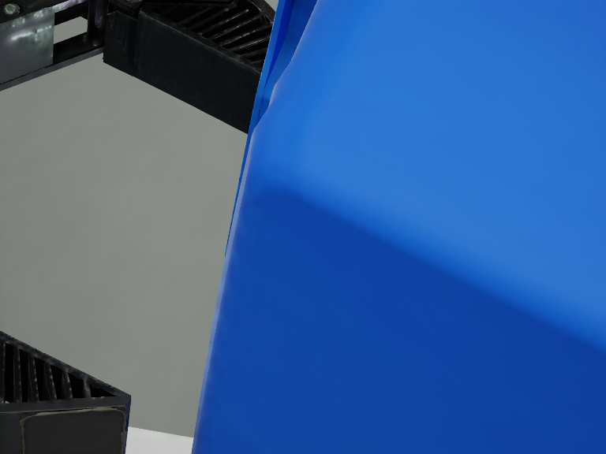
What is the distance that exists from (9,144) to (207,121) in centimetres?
26.4

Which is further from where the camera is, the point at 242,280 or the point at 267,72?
the point at 267,72

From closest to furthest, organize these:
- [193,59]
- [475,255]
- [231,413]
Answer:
[475,255]
[231,413]
[193,59]

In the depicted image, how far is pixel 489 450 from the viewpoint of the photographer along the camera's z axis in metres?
0.375

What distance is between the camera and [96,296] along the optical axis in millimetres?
2118

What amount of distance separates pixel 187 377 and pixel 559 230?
167.9 cm

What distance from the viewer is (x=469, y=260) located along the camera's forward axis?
0.339 metres

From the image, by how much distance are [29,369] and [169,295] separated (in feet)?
5.581

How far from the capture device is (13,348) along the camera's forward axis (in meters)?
0.410

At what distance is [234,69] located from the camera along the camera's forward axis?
476mm

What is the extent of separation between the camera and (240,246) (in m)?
0.369

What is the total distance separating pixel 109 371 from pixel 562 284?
5.621 feet

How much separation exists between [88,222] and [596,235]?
191.0 centimetres

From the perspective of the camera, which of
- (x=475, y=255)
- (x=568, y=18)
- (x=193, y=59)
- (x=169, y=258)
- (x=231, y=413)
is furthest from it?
(x=169, y=258)

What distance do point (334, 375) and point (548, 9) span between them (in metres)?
0.090

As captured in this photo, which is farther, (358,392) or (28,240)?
(28,240)

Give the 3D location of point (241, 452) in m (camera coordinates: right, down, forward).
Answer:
(-0.014, 0.054, 0.423)

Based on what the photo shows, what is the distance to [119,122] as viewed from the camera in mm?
2370

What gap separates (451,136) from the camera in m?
0.348

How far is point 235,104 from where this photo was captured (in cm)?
48.5

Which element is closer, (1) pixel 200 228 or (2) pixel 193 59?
(2) pixel 193 59

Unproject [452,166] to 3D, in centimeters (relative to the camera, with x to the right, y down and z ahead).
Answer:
(2.9, -1.2, 34.5)

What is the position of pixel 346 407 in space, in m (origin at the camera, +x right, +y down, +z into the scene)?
(0.009, 0.039, 0.389)
